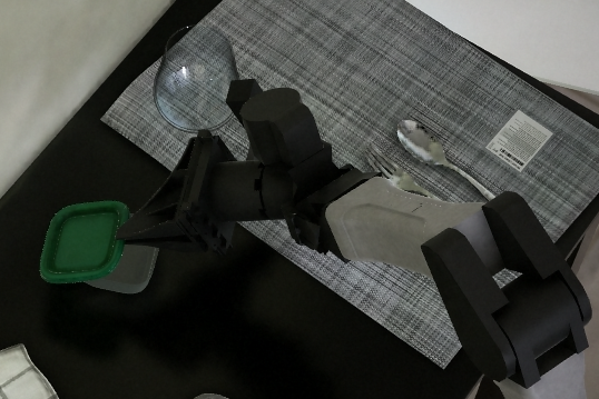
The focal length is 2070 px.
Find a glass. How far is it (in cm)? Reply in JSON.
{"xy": [199, 50], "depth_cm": 213.8}
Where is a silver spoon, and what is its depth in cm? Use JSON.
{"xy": [410, 129], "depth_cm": 214.4}
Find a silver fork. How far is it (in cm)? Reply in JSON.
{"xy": [406, 183], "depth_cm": 212.0}
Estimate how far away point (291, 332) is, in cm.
204.2
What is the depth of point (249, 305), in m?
2.055
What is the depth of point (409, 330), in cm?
204.2
